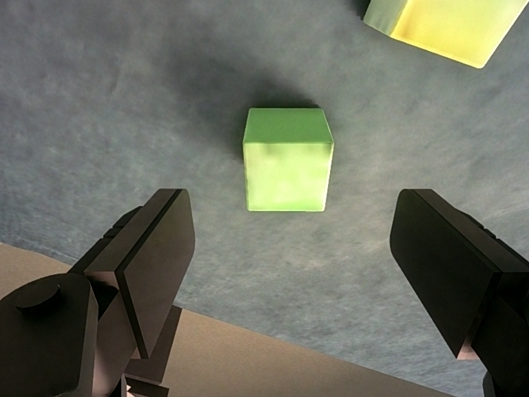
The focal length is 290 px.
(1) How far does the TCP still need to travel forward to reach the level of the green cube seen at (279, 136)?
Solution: The green cube seen at (279, 136): 3.9 cm.
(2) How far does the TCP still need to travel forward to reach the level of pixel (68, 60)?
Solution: Pixel (68, 60): 6.5 cm.
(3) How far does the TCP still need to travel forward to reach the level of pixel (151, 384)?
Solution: Pixel (151, 384): 14.2 cm.
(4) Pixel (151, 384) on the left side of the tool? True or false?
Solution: true
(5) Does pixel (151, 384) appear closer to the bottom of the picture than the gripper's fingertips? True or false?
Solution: True.
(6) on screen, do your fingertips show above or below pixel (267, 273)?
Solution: In the frame, the fingertips are above pixel (267, 273).
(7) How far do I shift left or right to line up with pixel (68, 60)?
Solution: I'd say 9.5 cm to the left.
